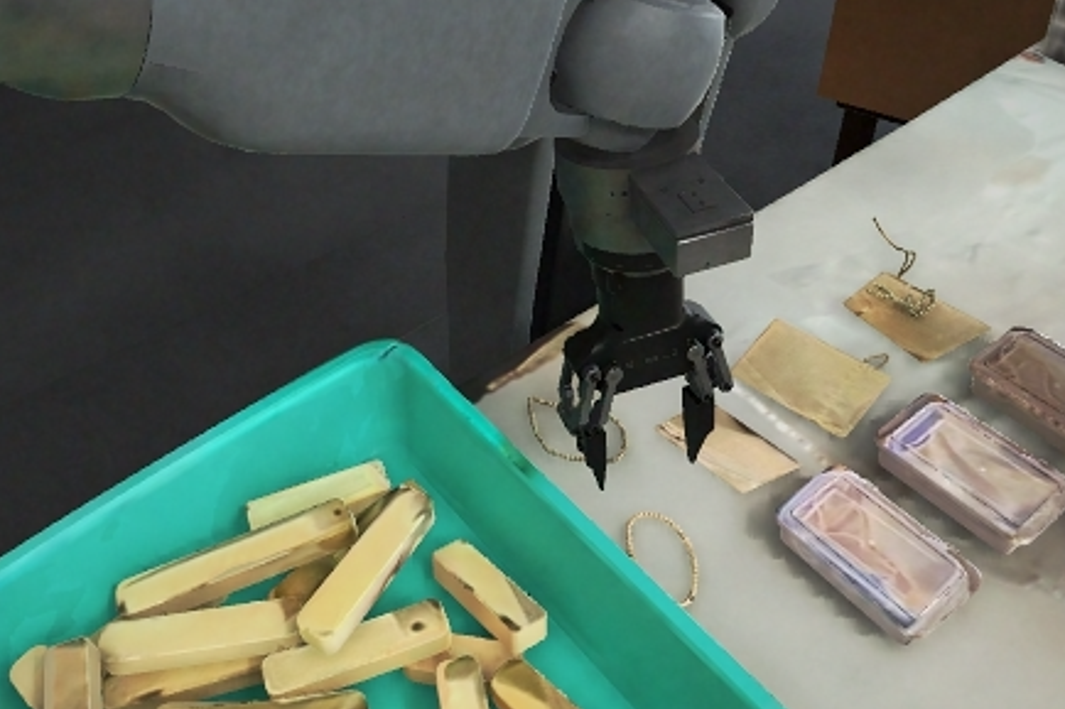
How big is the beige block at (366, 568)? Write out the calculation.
Physical size ≈ 11.6 cm
Edges: (309, 643), (424, 495)
Apparent size = √((424 - 309)² + (643 - 495)²) = 187 px
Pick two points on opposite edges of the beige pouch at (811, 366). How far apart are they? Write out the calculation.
Physical size ≈ 9.8 cm
Edges: (759, 336), (873, 401)
Apparent size = √((873 - 759)² + (401 - 336)²) = 131 px
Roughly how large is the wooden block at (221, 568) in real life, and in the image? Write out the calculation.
Physical size ≈ 16.0 cm
Edges: (118, 609), (353, 517)
Apparent size = √((353 - 118)² + (609 - 517)²) = 252 px
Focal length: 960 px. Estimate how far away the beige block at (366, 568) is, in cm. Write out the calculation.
Distance = focal length × physical size / apparent size = 960 × 11.6 / 187 = 59.6 cm
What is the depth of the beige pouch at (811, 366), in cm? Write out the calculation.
Distance = focal length × physical size / apparent size = 960 × 9.8 / 131 = 71.8 cm
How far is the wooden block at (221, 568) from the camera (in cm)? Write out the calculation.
Distance = focal length × physical size / apparent size = 960 × 16.0 / 252 = 61.0 cm
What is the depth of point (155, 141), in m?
2.328
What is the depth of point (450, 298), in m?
1.003
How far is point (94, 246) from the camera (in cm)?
203.7
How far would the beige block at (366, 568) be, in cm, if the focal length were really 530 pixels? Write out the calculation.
Distance = focal length × physical size / apparent size = 530 × 11.6 / 187 = 32.9 cm
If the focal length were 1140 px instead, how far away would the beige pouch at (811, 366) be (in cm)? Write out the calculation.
Distance = focal length × physical size / apparent size = 1140 × 9.8 / 131 = 85.3 cm
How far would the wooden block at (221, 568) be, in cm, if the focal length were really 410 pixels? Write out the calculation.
Distance = focal length × physical size / apparent size = 410 × 16.0 / 252 = 26.0 cm
